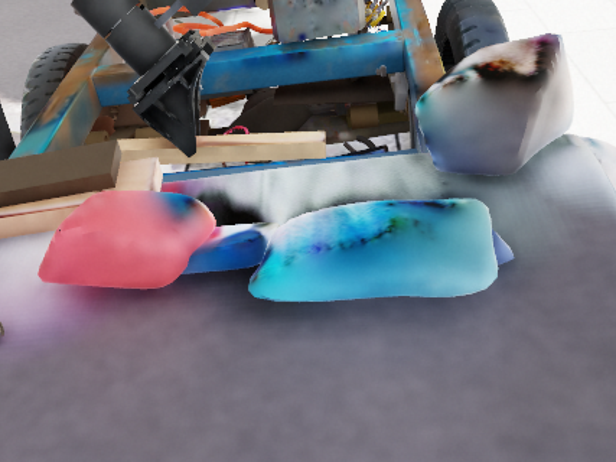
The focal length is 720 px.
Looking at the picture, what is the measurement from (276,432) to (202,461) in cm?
3.9

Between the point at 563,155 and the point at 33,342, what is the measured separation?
0.387 meters

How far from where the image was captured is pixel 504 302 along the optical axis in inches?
16.44

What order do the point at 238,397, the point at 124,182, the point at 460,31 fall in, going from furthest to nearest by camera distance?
the point at 460,31
the point at 124,182
the point at 238,397

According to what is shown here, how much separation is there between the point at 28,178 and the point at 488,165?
0.347 metres

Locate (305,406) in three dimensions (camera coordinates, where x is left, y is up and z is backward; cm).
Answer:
(0.2, -9.1, -37.4)

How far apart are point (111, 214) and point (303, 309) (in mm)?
132

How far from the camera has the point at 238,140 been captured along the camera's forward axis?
0.830 meters

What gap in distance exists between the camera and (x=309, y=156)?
833 millimetres

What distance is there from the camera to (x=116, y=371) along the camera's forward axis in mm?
414

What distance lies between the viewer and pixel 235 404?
381 millimetres

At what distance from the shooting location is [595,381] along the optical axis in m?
0.362

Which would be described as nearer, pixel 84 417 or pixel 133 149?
pixel 84 417

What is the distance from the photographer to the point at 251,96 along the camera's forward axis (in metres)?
1.629

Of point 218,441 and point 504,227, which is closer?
point 218,441

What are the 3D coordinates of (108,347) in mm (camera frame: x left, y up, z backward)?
(120, -70, -432)

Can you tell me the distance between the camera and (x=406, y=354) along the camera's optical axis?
39.5cm
